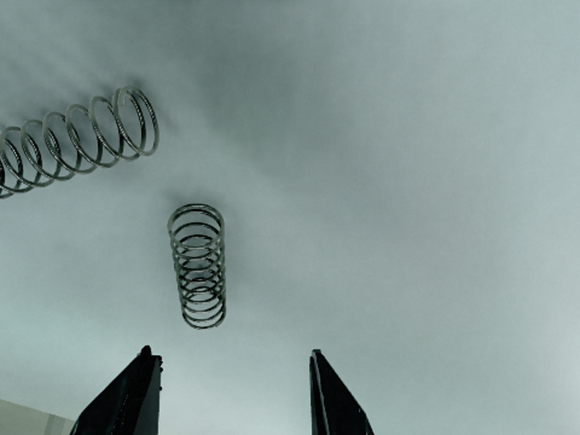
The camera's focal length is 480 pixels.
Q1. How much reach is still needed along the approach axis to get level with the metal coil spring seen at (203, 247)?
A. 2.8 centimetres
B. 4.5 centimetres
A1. A

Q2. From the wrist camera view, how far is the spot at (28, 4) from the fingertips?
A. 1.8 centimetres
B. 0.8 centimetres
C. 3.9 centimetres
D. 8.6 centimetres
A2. D

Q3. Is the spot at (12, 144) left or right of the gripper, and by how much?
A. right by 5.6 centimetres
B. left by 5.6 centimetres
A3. B

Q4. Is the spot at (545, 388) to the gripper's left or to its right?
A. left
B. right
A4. B

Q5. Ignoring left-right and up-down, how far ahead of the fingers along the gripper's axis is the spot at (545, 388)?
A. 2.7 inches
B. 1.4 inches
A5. A

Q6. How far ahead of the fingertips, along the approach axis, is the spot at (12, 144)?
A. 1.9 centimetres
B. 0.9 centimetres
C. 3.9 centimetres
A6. C

